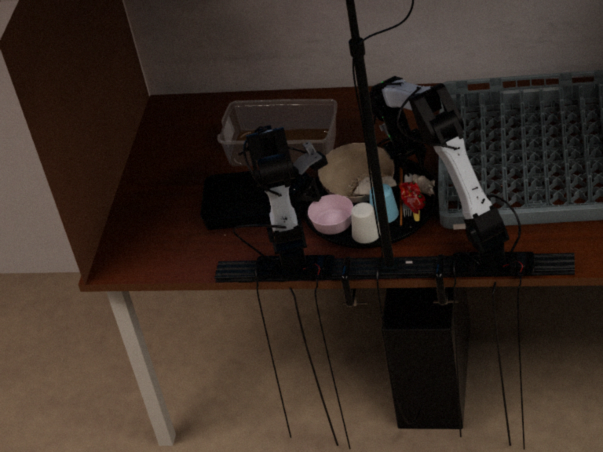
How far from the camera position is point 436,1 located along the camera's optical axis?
3.998 metres

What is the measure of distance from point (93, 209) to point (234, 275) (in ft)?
1.477

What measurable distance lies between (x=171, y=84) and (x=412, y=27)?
2.477 ft

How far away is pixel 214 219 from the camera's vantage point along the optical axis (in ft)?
12.542

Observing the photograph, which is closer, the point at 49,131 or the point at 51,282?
the point at 49,131

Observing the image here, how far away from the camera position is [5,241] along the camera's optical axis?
488.5 centimetres

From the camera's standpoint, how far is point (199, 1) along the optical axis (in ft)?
13.470

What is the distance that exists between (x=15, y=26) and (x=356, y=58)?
813mm

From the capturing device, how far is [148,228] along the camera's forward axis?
3908 mm

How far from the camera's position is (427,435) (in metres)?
4.187

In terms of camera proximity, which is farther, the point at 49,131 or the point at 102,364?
the point at 102,364

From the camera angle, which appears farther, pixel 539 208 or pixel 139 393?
pixel 139 393

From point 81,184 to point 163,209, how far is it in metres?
0.277

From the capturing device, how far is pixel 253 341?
4.570 meters

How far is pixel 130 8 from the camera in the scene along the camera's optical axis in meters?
4.153

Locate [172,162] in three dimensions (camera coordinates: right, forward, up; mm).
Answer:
(-364, 4106, 181)

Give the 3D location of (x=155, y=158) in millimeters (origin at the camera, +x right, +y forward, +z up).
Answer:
(-413, 4128, 190)
